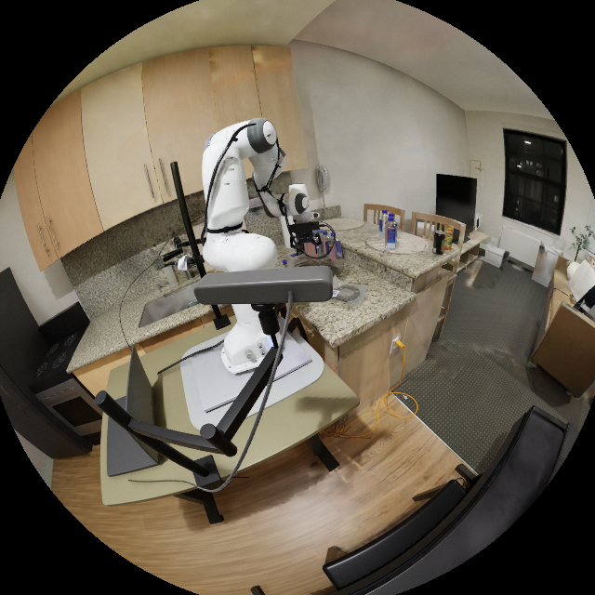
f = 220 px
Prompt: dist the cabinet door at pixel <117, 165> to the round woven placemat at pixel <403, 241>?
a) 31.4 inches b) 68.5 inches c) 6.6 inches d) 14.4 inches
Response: b) 68.5 inches

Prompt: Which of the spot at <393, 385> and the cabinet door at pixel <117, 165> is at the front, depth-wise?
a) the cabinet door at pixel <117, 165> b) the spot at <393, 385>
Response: a) the cabinet door at pixel <117, 165>

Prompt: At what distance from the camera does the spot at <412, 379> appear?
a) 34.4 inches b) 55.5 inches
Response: b) 55.5 inches

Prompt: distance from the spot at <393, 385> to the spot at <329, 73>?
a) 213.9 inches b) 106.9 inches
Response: b) 106.9 inches

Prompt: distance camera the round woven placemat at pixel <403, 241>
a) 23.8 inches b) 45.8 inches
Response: b) 45.8 inches

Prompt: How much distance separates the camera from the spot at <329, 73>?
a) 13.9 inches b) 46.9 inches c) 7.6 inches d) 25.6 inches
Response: b) 46.9 inches

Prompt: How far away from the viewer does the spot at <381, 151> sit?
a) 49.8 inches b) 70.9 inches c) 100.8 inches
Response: b) 70.9 inches

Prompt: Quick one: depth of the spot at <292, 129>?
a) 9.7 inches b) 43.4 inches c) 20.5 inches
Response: b) 43.4 inches

